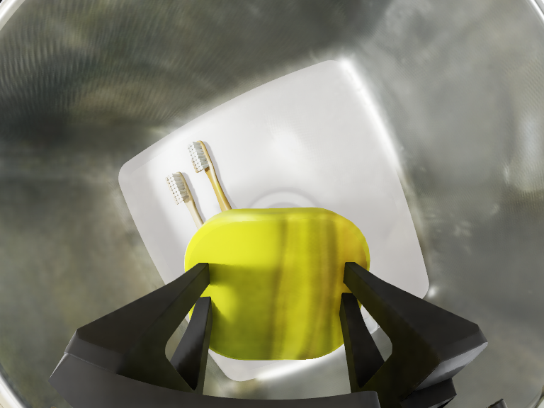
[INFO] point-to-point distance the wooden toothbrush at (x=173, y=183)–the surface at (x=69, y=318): 0.15 m
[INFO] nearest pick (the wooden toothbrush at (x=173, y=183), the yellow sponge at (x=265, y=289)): the yellow sponge
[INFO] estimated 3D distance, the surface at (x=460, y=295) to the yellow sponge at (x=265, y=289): 0.23 m
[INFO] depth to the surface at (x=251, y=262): 0.10 m
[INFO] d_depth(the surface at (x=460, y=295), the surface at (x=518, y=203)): 0.08 m
